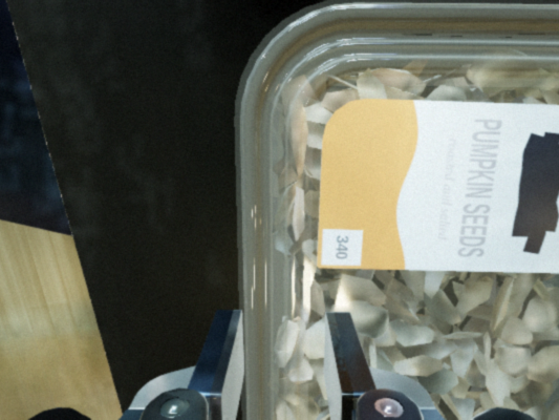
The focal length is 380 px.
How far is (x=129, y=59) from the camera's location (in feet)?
0.555

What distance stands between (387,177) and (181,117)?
104 mm

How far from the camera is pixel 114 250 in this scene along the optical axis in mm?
189

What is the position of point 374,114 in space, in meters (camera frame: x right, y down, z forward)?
(0.027, -0.027, 0.108)

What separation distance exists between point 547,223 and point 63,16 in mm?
202

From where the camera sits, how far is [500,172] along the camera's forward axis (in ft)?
0.365

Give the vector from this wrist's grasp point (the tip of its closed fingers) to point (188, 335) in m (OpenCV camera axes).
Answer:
(-0.049, 0.026, 0.083)

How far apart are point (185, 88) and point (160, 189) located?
48 millimetres

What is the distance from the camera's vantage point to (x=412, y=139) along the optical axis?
109mm

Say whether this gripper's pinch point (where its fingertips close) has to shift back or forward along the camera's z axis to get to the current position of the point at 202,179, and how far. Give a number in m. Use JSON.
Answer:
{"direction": "forward", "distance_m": 0.065}

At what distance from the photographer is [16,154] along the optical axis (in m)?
0.467

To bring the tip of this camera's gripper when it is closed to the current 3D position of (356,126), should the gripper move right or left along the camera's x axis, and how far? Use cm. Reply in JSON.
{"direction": "right", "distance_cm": 2.1}

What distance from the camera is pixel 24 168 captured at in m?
0.471

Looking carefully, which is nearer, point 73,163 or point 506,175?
point 506,175

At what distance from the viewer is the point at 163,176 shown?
18.1 cm

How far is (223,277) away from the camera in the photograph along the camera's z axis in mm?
192

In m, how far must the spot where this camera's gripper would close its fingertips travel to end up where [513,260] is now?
0.075

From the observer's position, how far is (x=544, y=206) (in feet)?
0.372

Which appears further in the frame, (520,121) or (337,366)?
(520,121)

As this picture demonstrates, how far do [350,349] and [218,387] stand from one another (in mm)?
33

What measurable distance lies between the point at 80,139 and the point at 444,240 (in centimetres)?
16.1

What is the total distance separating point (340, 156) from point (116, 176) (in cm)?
11.8

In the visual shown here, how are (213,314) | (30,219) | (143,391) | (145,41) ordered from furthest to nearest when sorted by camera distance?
(30,219) > (213,314) > (145,41) > (143,391)

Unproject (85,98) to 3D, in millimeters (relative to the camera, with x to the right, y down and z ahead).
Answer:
(-87, -50, 173)

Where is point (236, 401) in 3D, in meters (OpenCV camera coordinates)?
(-0.011, 0.050, 0.099)

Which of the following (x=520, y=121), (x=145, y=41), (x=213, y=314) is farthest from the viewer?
(x=213, y=314)

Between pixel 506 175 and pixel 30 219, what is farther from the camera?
pixel 30 219
